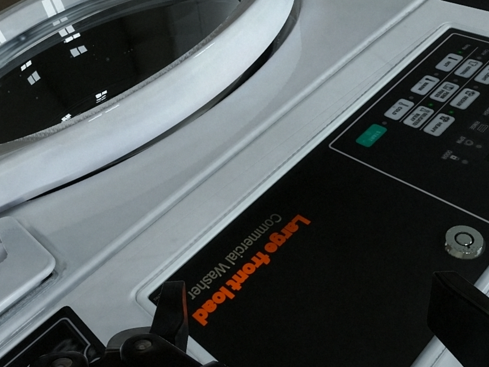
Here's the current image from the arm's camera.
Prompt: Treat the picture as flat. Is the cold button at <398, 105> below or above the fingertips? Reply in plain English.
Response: In the picture, the cold button at <398, 105> is above the fingertips.

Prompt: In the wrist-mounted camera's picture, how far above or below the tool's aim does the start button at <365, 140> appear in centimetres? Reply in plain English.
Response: To line the gripper up with the start button at <365, 140> in its own frame, it must move 3.1 centimeters up.

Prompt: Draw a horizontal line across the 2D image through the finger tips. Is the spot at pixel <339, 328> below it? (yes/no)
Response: Yes.

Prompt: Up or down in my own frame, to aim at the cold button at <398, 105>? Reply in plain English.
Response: To point straight at the cold button at <398, 105>, the robot's hand shifts in its camera picture up.

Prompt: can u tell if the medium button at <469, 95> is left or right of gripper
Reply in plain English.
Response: For alignment with the medium button at <469, 95>, the direction of travel is right.

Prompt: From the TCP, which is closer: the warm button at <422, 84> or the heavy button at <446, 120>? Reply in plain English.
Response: When the warm button at <422, 84> and the heavy button at <446, 120> are compared by distance to the fingertips, the closer is the heavy button.

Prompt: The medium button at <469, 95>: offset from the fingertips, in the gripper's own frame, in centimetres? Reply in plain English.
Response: Measured from the fingertips in gripper coordinates, the medium button at <469, 95> lies 15.2 centimeters to the right, 6.0 centimeters up and 18.5 centimeters forward.

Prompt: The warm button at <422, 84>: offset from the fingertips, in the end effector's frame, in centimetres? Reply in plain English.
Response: Measured from the fingertips in gripper coordinates, the warm button at <422, 84> lies 12.5 centimeters to the right, 6.7 centimeters up and 20.6 centimeters forward.

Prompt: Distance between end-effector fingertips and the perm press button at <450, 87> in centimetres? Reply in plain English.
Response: The distance separating the perm press button at <450, 87> from the fingertips is 25.1 centimeters.

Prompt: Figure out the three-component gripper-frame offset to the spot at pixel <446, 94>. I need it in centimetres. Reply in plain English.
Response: The arm brings its fingertips to the spot at pixel <446, 94> by translating the gripper 13.7 centimeters to the right, 6.0 centimeters up and 19.1 centimeters forward.

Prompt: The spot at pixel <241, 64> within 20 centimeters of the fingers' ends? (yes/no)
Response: no

